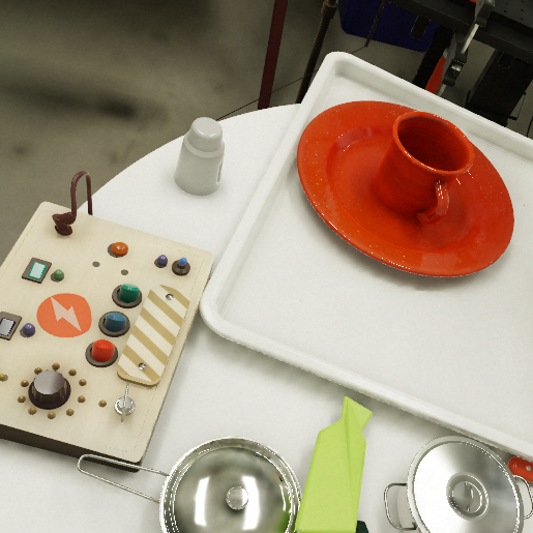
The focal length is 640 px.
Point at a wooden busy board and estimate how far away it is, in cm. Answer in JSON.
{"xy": [23, 366], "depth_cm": 45.7}
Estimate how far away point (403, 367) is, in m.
0.592
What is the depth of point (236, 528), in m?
0.436
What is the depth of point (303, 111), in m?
0.713
